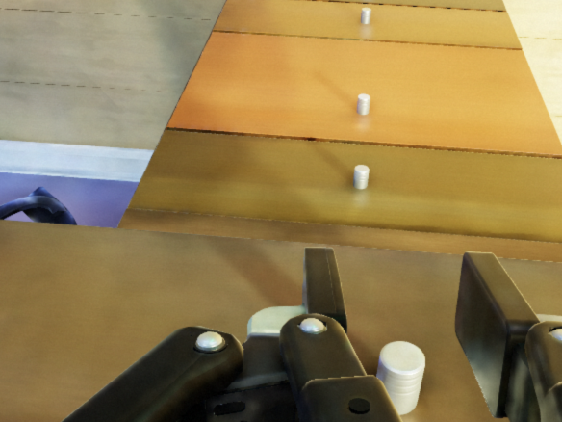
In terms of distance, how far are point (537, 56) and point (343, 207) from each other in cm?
79.6

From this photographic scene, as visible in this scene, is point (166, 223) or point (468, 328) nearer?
point (468, 328)

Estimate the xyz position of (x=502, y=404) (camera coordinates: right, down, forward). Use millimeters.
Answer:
(43, 38, 138)

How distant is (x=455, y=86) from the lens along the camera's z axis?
0.716m

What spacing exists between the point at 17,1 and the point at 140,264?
1.144 m

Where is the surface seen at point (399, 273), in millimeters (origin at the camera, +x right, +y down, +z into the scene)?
(38, 20, 224)

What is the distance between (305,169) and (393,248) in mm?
122

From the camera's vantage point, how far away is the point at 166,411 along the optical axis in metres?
0.103

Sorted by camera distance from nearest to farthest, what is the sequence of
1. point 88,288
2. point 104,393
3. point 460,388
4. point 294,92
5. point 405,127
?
point 104,393
point 460,388
point 88,288
point 405,127
point 294,92

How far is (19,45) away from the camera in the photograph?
4.183ft

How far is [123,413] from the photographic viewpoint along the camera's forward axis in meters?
0.100

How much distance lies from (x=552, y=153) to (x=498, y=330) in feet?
1.690

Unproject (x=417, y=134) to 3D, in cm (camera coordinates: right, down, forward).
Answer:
(12.1, -6.8, 63.4)

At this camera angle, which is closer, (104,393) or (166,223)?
(104,393)

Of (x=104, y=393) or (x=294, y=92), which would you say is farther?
(x=294, y=92)

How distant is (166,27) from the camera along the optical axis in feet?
4.029

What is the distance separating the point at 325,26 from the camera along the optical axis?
83.5 cm

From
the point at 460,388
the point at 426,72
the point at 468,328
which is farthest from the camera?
the point at 426,72

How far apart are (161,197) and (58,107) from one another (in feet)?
2.883

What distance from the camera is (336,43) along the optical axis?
2.615 ft

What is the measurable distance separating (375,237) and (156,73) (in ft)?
2.849

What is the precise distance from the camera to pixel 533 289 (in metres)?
0.219

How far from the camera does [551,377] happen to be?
0.364 feet
